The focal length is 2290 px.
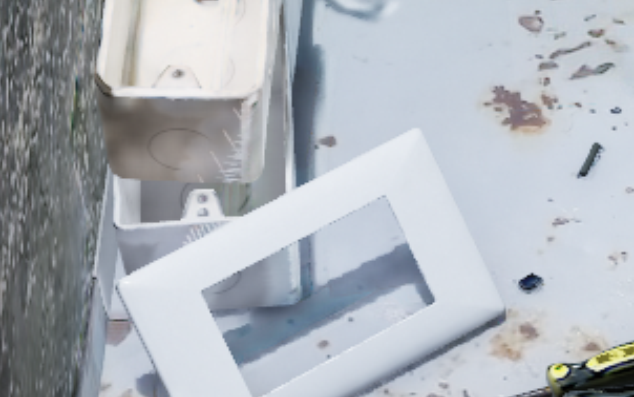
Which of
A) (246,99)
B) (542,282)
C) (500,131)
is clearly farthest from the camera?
(500,131)

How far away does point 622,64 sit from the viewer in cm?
86.7

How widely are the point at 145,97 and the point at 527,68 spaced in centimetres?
18.8

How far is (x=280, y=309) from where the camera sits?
2.607 feet

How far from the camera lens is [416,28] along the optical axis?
88.9cm

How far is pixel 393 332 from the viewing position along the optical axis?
2.512ft

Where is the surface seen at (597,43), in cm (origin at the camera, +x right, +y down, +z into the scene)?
(10.7, -5.9, 87.6)

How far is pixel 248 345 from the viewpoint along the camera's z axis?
78.4cm

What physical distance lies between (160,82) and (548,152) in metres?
0.167

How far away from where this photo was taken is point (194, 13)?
2.706 feet

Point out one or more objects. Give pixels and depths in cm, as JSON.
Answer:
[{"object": "small black yellow screwdriver", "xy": [630, 366], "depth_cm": 75.0}, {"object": "cream wall box", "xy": [162, 101], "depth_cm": 74.2}, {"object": "white cover plate", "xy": [175, 328], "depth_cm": 74.3}]

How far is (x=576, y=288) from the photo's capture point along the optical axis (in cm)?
79.3

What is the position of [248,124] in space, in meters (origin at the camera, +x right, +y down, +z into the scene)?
(-0.022, -0.024, 0.751)

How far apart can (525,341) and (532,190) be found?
0.071 metres

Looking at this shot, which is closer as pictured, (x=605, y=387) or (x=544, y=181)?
(x=605, y=387)

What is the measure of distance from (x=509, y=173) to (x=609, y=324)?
80mm

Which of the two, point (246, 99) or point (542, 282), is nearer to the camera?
point (246, 99)

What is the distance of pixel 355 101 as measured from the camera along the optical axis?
0.863 metres
